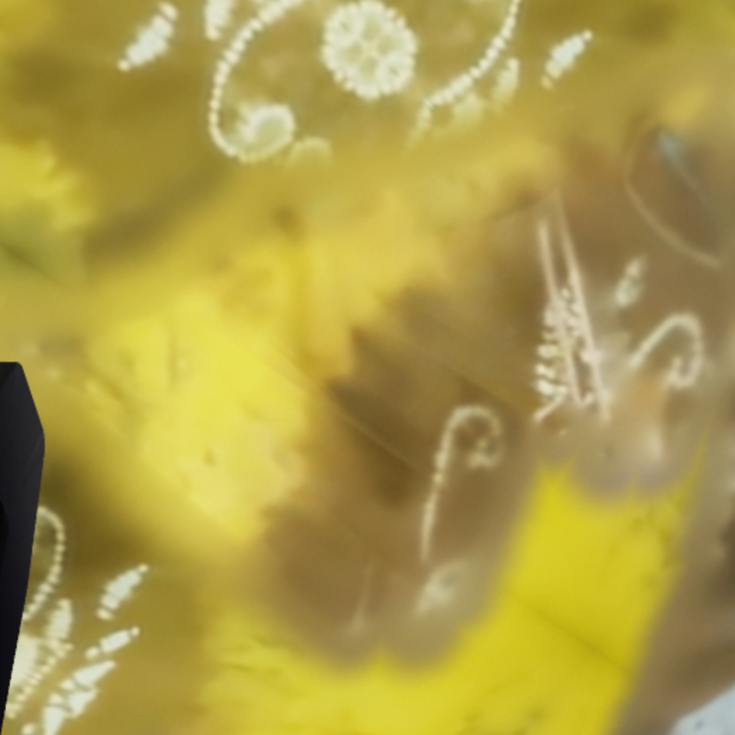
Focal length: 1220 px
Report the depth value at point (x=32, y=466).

Around 140 mm

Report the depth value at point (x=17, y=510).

Around 134 mm

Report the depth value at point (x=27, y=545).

Around 138 mm

